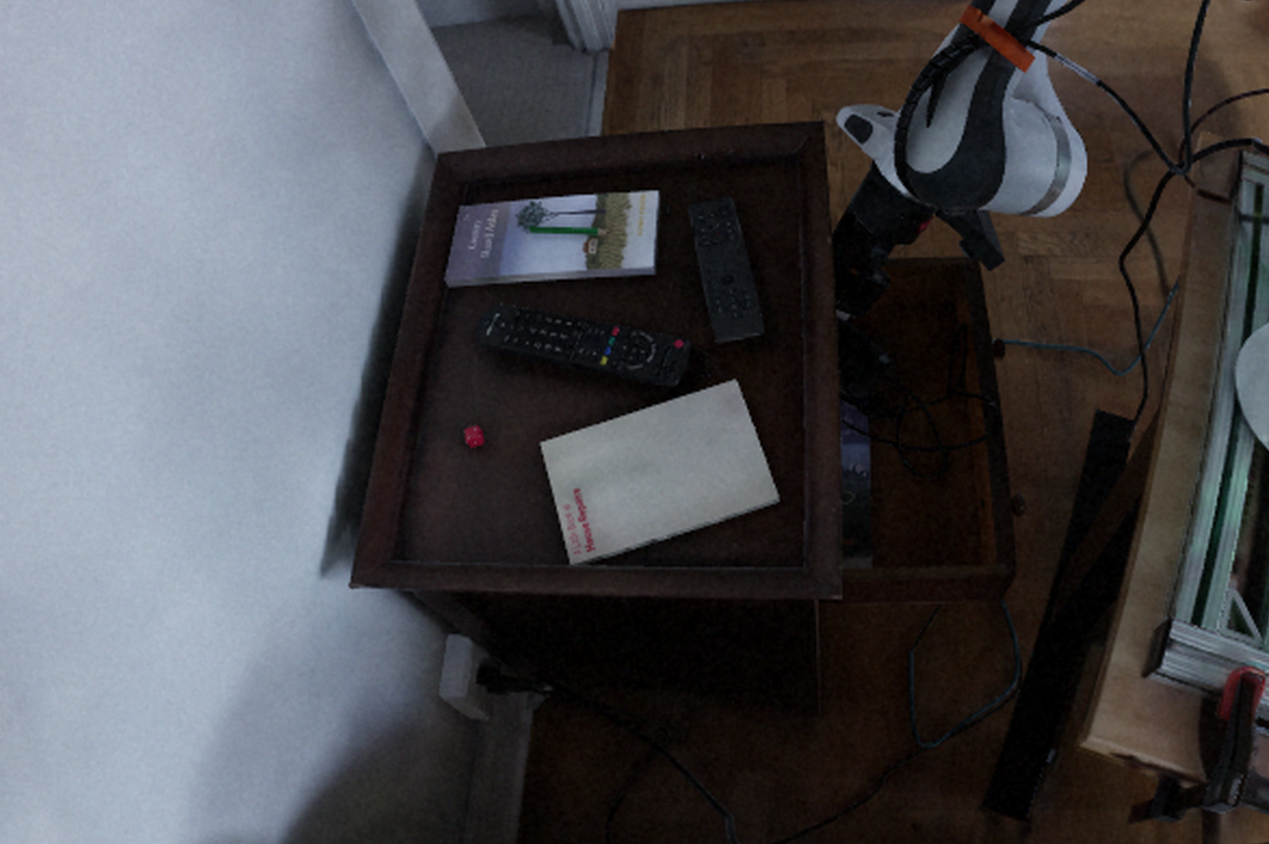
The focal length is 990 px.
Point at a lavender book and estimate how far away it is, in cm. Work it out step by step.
Location: (501, 245)
Opposite edges: (453, 245), (657, 232)
Size in the image = √((657 - 453)² + (245 - 232)²) = 204 px
True size ≈ 21.8 cm
Distance = focal length × true size / size in the image = 990 × 21.8 / 204 = 105.8 cm
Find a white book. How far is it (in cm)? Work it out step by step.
Location: (594, 470)
Opposite edges: (556, 505), (757, 440)
Size in the image = √((757 - 556)² + (505 - 440)²) = 211 px
True size ≈ 18.5 cm
Distance = focal length × true size / size in the image = 990 × 18.5 / 211 = 86.8 cm
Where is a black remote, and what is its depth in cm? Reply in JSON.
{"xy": [670, 358], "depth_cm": 88.9}
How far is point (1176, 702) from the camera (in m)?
0.617
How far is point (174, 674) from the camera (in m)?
0.685
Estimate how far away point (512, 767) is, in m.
1.384
